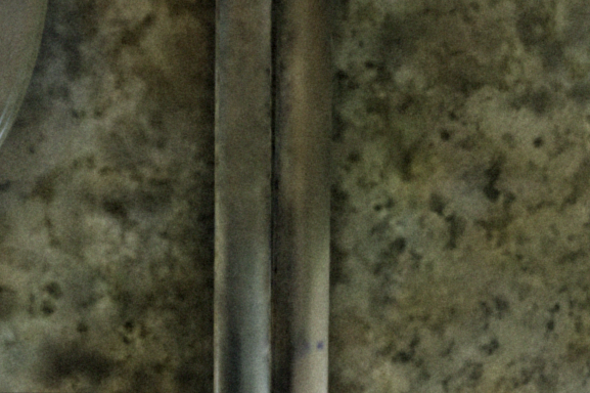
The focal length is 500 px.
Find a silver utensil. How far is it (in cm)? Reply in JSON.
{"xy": [247, 71], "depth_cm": 12.5}
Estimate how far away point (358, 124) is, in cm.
14.5
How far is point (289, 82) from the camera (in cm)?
12.9
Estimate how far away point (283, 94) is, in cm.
13.0
